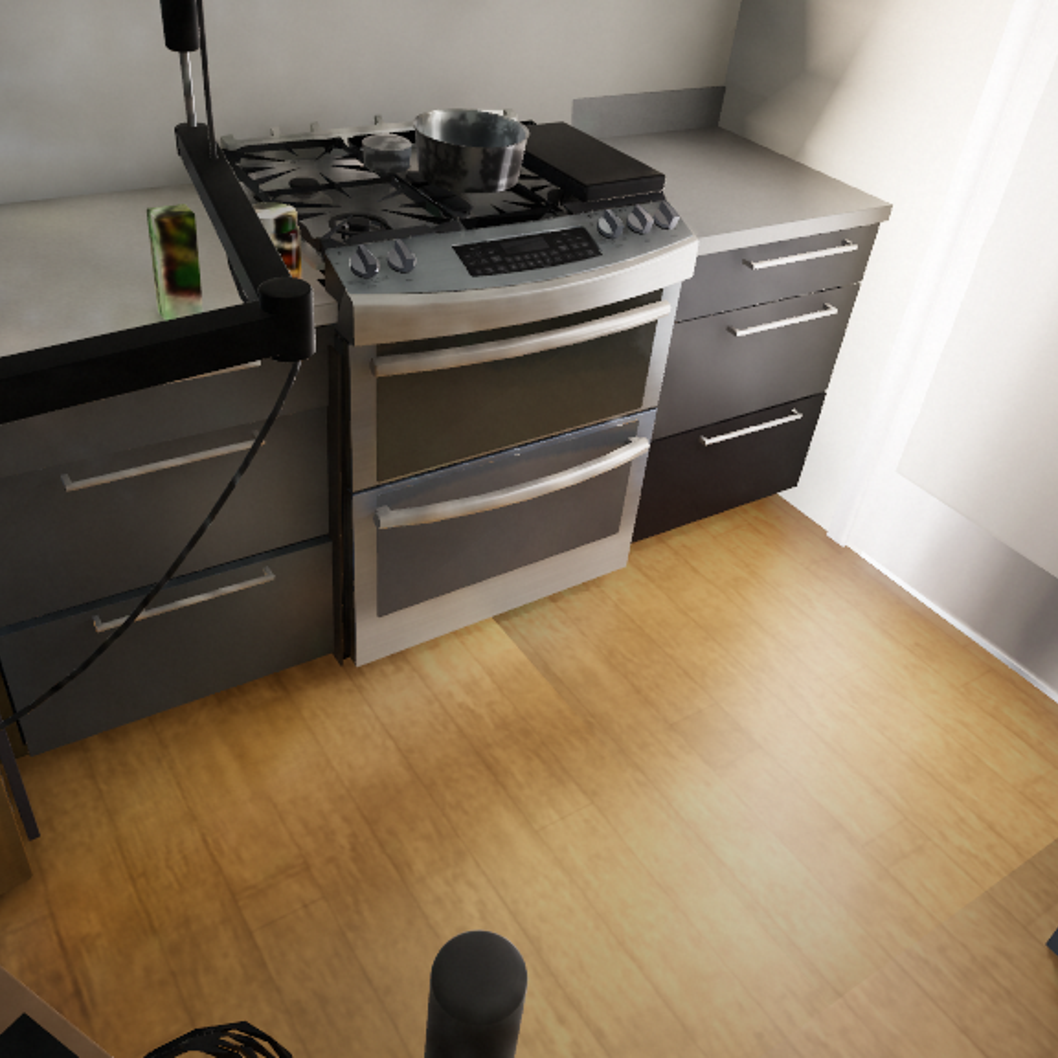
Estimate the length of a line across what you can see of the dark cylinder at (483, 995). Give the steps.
Actual span ~ 9.6 cm
Edges: (430, 991), (525, 999)
Span in the image = sqrt((525 - 430)**2 + (999 - 991)**2) = 95 px
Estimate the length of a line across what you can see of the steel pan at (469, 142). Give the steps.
Actual span ~ 20.7 cm
Edges: (416, 150), (523, 150)
Span in the image = 523 - 416 = 107 px
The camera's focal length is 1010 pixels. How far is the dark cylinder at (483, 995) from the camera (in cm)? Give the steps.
Depth = focal length * actual span / span in the image = 1010 * 9.6 / 95 = 102.1 cm
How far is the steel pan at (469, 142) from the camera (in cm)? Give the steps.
Depth = focal length * actual span / span in the image = 1010 * 20.7 / 107 = 195.4 cm
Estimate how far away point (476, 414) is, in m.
1.976
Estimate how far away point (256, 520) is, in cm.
191.0
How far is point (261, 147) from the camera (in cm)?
207.3
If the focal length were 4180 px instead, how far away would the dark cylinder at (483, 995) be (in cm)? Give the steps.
Depth = focal length * actual span / span in the image = 4180 * 9.6 / 95 = 422.4 cm
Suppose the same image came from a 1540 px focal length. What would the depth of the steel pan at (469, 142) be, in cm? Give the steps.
Depth = focal length * actual span / span in the image = 1540 * 20.7 / 107 = 297.9 cm
